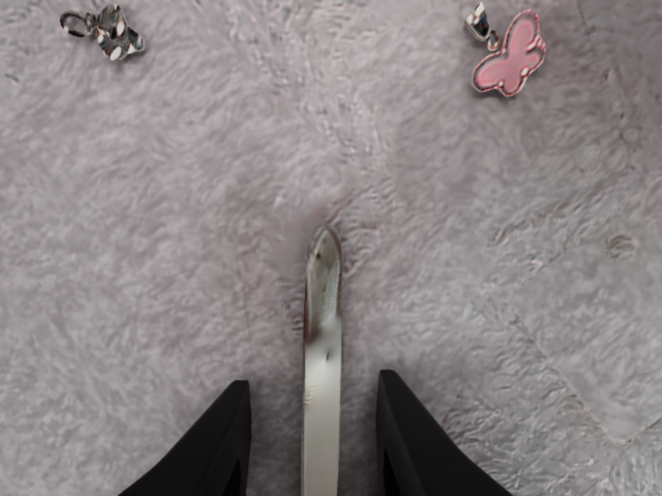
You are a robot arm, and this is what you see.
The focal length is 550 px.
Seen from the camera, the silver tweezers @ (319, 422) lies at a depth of 10.9 cm.
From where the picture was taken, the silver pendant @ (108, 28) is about 9.8 cm away.
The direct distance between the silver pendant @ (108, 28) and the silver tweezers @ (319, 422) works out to 8.3 cm.
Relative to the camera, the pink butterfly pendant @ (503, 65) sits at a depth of 10.0 cm.
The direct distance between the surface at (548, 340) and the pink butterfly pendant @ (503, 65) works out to 5.5 cm.
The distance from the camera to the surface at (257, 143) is 10.5 cm.
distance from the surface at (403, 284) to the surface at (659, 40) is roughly 6.5 cm
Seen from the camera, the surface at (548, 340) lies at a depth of 11.2 cm.
